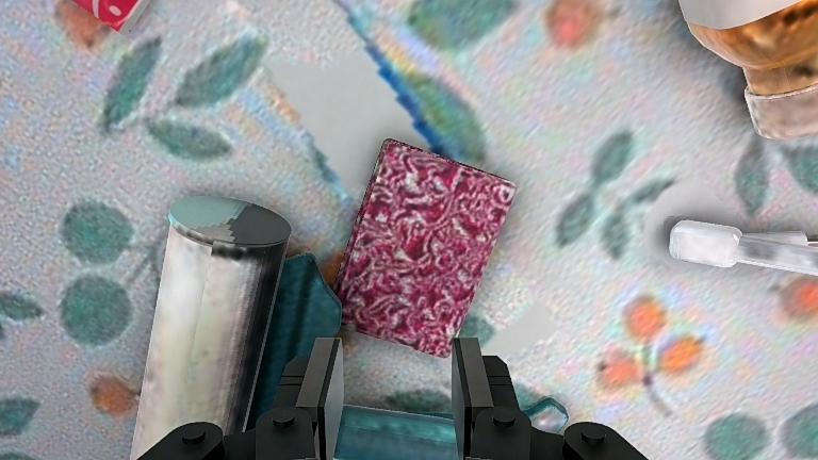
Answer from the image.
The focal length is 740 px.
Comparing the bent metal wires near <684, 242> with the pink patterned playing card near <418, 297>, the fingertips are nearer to the pink patterned playing card.
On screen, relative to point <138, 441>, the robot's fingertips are higher.
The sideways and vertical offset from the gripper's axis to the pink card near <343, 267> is 2.5 cm left and 1.8 cm down.
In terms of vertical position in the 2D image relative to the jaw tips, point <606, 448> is further down.
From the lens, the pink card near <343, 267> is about 32.4 cm away.
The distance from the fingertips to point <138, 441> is 16.7 cm.
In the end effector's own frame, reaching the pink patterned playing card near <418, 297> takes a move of 0.7 cm right, 3.0 cm down and 12.0 cm forward.
